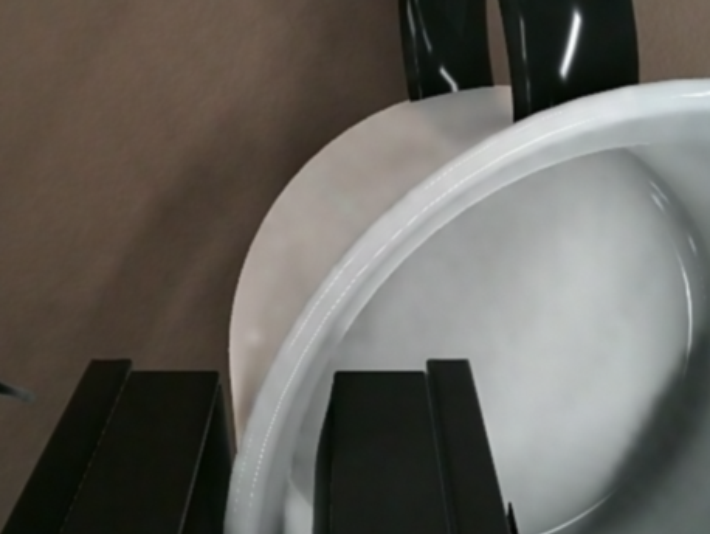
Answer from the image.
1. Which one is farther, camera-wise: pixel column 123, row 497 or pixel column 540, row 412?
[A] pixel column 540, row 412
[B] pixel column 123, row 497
A
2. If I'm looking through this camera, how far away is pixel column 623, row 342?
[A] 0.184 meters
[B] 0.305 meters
A
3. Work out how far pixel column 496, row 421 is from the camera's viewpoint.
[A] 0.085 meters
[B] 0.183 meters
B
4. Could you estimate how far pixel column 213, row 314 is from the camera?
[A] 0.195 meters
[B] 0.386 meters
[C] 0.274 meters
A
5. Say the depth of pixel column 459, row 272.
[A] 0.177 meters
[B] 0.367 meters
A
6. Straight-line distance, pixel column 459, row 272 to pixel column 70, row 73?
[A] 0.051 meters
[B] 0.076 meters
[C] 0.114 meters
B
